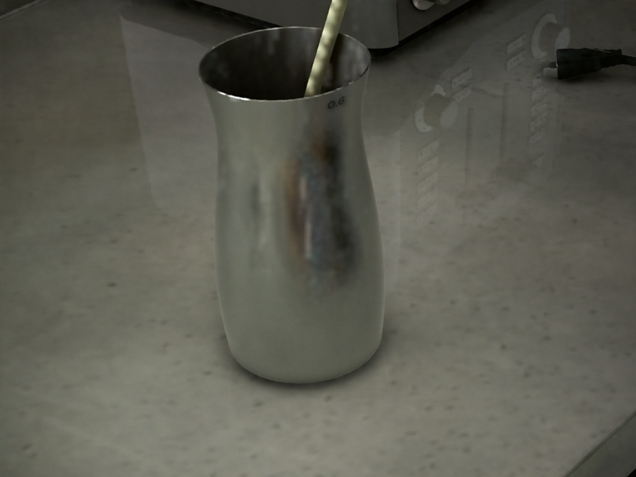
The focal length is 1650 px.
| nearer the camera, the black power cord at pixel (577, 60) or the thin stick at pixel (325, 50) | thin stick |
| depth of the cocktail shaker at pixel (293, 318) (m) | 0.802 |
| depth reading for the spot at (59, 220) (m) | 0.986 |
